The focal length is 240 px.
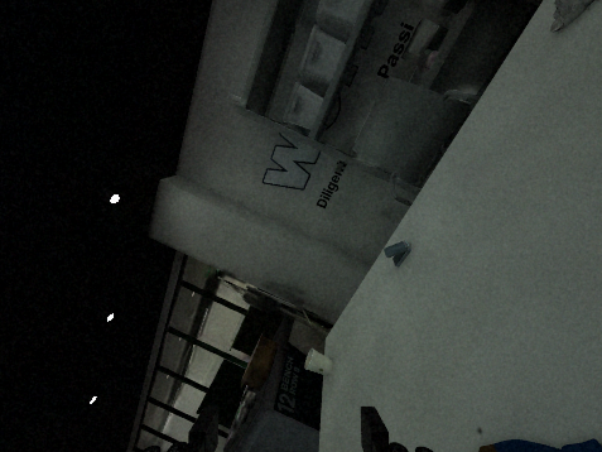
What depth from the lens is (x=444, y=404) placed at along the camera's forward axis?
35.3cm

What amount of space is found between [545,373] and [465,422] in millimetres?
126

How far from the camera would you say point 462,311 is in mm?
399

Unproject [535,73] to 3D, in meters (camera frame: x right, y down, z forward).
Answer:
(0.500, -0.316, 0.490)

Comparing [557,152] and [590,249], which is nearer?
[590,249]

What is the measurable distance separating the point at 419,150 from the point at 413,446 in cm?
137.7

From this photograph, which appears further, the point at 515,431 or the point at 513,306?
the point at 513,306

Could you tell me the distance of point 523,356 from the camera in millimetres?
284

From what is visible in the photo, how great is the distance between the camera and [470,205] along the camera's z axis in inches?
19.80

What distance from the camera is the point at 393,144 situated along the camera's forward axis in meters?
1.417

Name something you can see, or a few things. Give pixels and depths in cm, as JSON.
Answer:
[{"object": "white cup", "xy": [317, 360], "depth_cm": 81.2}, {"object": "small grey blue clip", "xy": [401, 253], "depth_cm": 67.7}, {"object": "chair", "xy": [405, 110], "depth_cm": 131.8}]

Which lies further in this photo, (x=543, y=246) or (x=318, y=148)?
(x=318, y=148)

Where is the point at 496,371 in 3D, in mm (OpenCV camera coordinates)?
(262, 189, 305)

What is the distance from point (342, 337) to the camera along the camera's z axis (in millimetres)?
845

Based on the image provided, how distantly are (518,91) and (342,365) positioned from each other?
0.842m

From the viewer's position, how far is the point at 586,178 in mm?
306

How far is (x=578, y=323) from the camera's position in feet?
0.817

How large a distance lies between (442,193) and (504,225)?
255 millimetres
